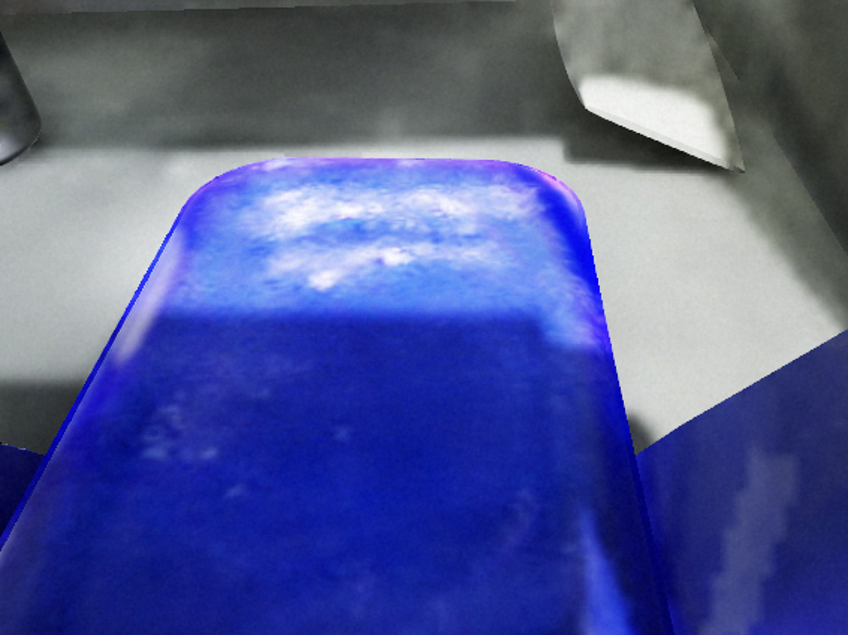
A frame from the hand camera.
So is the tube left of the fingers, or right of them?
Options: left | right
right
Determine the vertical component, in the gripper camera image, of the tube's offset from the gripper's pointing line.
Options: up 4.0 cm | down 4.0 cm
up 4.0 cm
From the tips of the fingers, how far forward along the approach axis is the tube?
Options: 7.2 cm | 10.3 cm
10.3 cm
